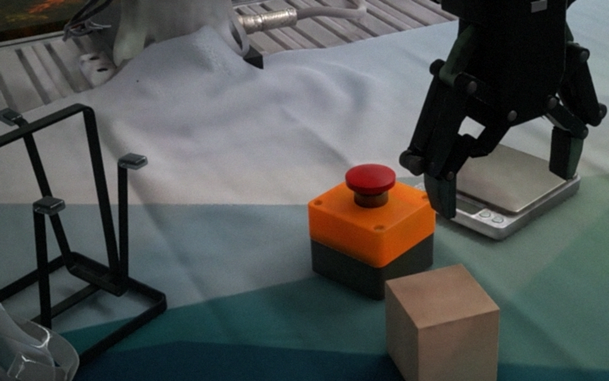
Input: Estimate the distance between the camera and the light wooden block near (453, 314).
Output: 63.5 cm or so.
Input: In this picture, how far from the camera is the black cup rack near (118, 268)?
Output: 78.4 cm or so.
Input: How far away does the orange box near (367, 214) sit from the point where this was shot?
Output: It's roughly 75.1 cm from the lens.
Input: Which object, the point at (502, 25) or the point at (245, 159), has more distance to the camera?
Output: The point at (245, 159) is the farther one.
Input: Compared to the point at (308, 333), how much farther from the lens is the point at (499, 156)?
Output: The point at (499, 156) sits 19.4 cm further back.
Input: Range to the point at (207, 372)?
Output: 69.2 cm, roughly.
